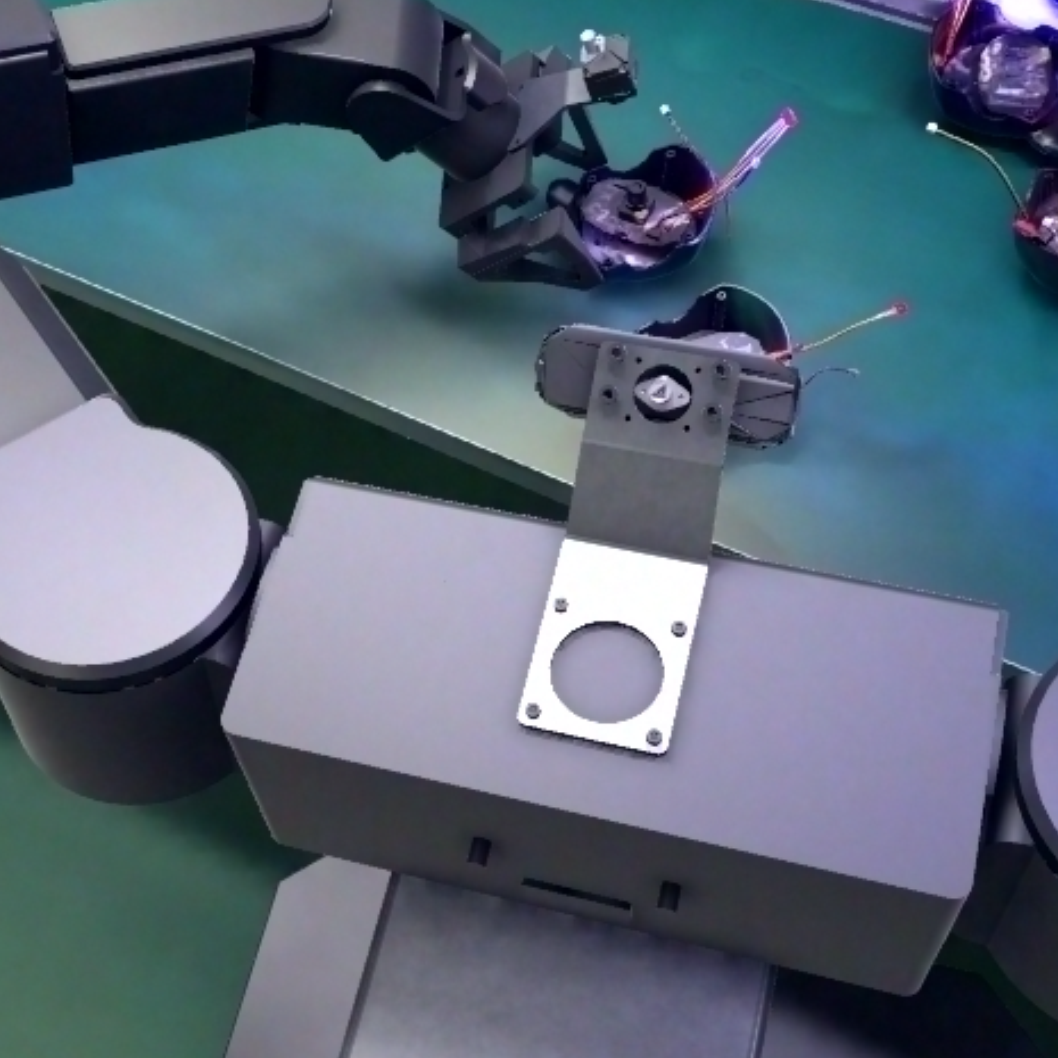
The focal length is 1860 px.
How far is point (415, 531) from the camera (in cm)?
69.4
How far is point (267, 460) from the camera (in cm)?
200.7
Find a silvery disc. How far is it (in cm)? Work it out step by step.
Position in the image: (635, 217)
Endpoints: (591, 191), (682, 236)
Apparent span = sqrt((682 - 591)**2 + (236 - 191)**2) = 102 px
Actual span ~ 6.4 cm
Depth = focal length * actual span / apparent span = 1860 * 6.4 / 102 = 116.7 cm
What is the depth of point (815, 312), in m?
1.101
